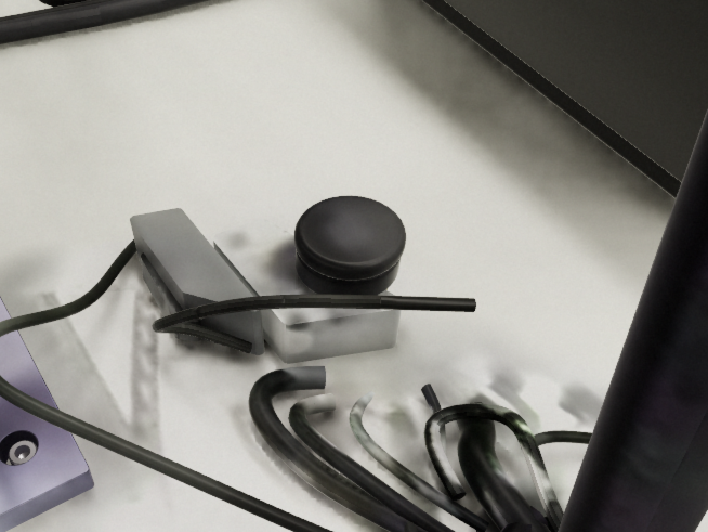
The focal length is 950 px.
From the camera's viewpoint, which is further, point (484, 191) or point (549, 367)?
point (484, 191)

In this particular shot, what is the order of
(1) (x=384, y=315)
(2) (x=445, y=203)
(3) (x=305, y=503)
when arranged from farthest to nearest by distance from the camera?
(2) (x=445, y=203) > (1) (x=384, y=315) > (3) (x=305, y=503)

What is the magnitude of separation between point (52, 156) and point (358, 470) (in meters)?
0.281

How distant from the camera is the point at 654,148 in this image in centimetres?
52.9

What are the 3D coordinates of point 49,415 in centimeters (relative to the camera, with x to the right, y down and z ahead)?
(-11.2, 5.5, 34.0)

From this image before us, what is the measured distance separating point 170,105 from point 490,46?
0.681 ft

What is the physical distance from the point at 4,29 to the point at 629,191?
405 millimetres

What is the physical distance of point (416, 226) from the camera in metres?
0.522

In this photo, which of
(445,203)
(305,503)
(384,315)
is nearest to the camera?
(305,503)

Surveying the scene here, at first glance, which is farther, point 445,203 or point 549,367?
point 445,203

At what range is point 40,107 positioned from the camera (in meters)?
0.581

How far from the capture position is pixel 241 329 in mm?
443

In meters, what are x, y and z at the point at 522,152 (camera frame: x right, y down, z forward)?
(0.097, -0.066, 0.566)

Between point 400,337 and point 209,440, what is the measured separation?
0.354 feet

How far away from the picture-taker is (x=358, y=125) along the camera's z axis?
57.9 centimetres

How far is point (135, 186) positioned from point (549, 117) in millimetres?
250

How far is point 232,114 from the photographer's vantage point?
22.91 inches

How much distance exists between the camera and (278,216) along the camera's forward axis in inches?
20.61

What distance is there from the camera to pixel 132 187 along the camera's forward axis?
0.535 m

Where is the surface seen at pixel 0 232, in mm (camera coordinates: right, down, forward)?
(-194, -19, 507)

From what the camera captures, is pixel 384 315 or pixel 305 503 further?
pixel 384 315

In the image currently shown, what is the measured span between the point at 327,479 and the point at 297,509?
0.75 inches

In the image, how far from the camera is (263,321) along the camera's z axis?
1.491 ft
